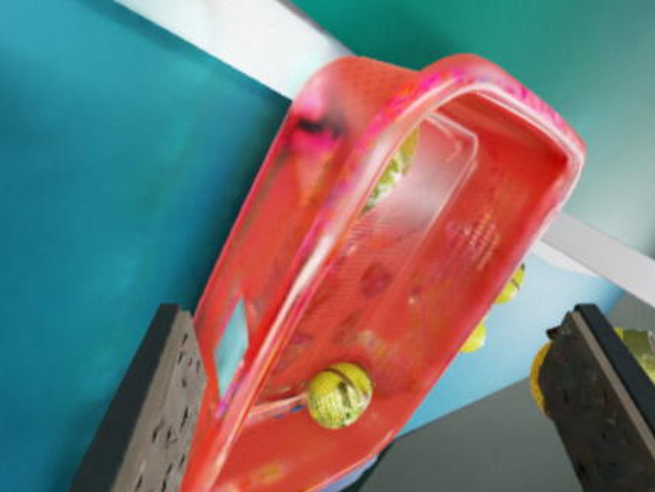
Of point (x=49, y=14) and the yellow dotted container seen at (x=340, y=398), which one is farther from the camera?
The yellow dotted container seen at (x=340, y=398).
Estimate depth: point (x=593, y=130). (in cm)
58.4 centimetres.
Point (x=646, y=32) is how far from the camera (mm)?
517 millimetres.
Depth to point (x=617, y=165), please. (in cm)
76.1 centimetres.
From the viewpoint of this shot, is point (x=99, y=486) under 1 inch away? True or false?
False.
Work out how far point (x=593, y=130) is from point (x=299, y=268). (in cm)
55.1 centimetres.
